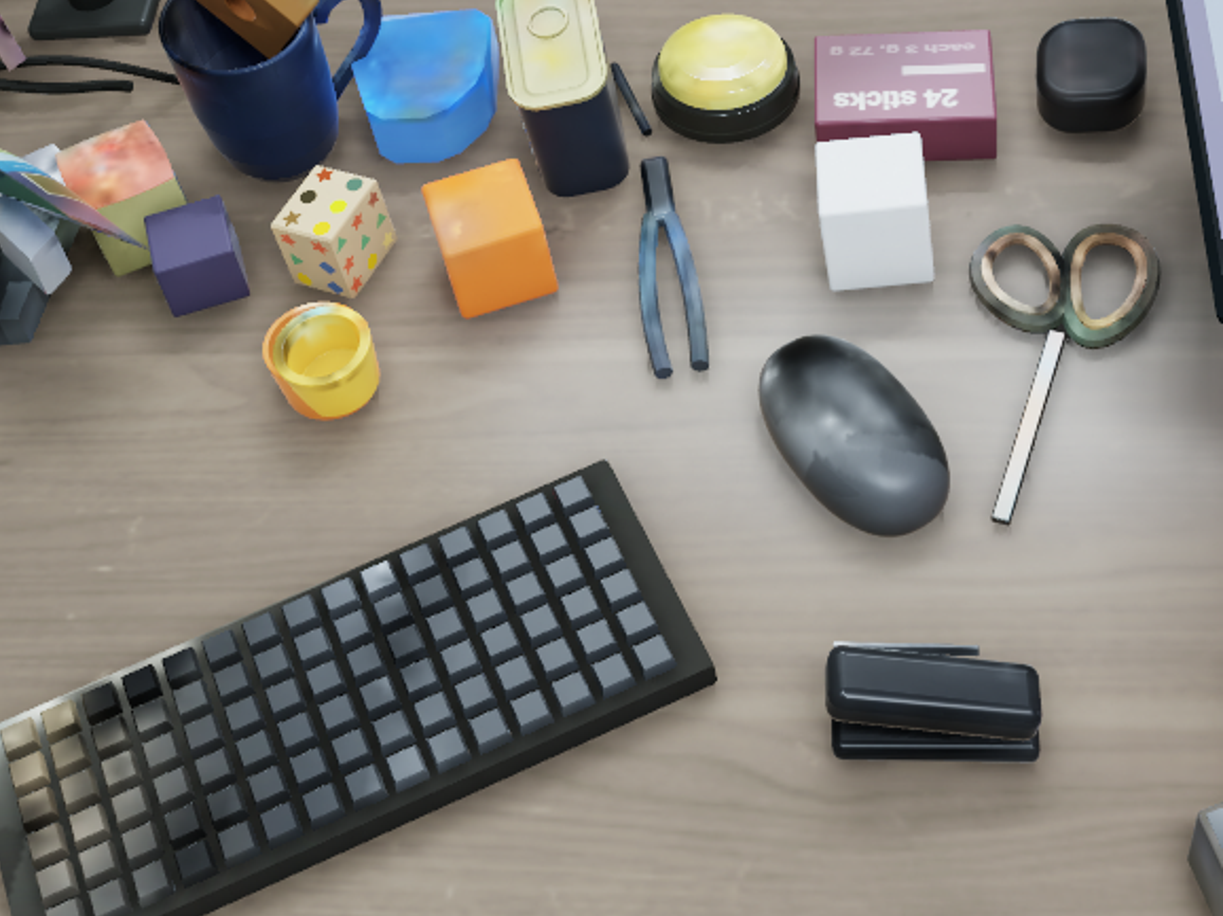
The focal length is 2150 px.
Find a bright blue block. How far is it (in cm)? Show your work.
Location: (458, 77)
Opposite edges: (360, 93), (497, 82)
Apparent size = sqrt((497 - 360)^2 + (93 - 82)^2) = 137 px
Physical size: about 7.9 cm
Depth = focal length * physical size / apparent size = 2150 * 7.9 / 137 = 124.0 cm
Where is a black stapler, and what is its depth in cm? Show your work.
Location: (942, 724)
Opposite edges: (825, 700), (1040, 704)
Apparent size = sqrt((1040 - 825)^2 + (704 - 700)^2) = 215 px
Physical size: about 9.1 cm
Depth = focal length * physical size / apparent size = 2150 * 9.1 / 215 = 91.0 cm
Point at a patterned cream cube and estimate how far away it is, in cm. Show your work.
Location: (348, 218)
Opposite edges: (290, 199), (378, 262)
Apparent size = sqrt((378 - 290)^2 + (262 - 199)^2) = 108 px
Physical size: about 6.1 cm
Depth = focal length * physical size / apparent size = 2150 * 6.1 / 108 = 121.4 cm
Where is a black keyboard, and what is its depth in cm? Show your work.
Location: (364, 680)
Opposite edges: (0, 865), (662, 565)
Apparent size = sqrt((662 - 0)^2 + (865 - 565)^2) = 727 px
Physical size: about 33.1 cm
Depth = focal length * physical size / apparent size = 2150 * 33.1 / 727 = 97.9 cm
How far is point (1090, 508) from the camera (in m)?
1.011
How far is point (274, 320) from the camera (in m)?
1.170
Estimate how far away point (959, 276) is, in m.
1.110
